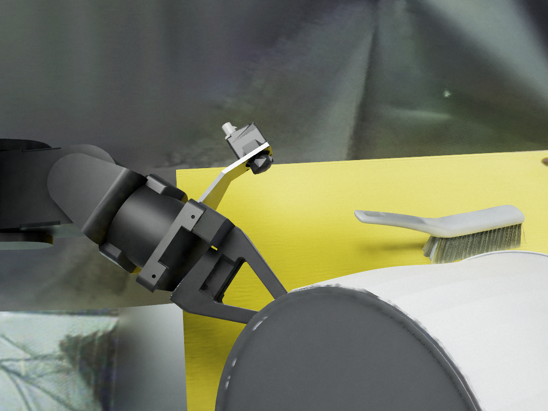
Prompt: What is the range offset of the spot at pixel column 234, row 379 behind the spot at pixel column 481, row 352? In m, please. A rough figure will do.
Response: 0.08 meters

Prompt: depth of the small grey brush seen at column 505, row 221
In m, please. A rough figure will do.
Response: 0.75 meters

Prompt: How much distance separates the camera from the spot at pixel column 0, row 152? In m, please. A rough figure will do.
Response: 0.41 meters

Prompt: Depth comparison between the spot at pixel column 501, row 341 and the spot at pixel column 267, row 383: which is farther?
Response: The spot at pixel column 267, row 383

